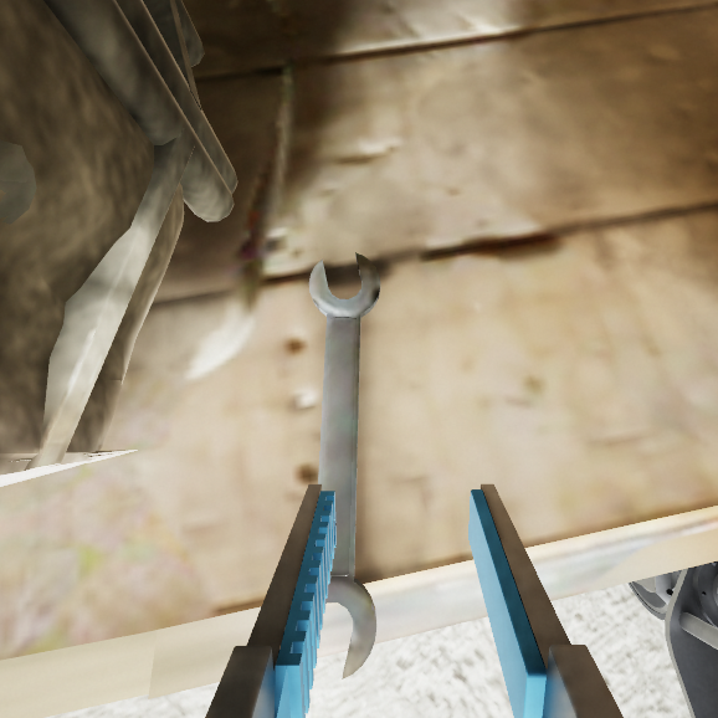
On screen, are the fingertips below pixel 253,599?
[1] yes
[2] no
[2]

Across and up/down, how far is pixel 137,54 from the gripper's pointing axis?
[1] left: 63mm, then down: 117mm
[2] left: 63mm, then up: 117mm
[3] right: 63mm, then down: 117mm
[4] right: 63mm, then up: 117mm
[2]

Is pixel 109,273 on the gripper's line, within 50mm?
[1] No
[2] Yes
[1]

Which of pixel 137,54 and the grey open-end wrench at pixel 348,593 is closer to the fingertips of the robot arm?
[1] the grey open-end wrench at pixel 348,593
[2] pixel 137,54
[1]

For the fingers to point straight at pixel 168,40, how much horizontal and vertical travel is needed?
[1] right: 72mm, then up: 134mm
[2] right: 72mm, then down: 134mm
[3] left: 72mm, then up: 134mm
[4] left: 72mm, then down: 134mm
[3]

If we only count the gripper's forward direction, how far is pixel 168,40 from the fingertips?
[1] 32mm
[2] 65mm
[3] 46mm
[3]

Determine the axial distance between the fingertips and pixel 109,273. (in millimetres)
6mm

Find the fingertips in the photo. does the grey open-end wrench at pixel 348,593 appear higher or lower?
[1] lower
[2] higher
[1]

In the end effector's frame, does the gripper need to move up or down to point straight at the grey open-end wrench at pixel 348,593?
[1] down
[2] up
[1]

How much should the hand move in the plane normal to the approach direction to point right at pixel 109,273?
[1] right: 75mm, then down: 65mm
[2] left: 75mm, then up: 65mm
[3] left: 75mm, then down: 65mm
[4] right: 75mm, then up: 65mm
[2]

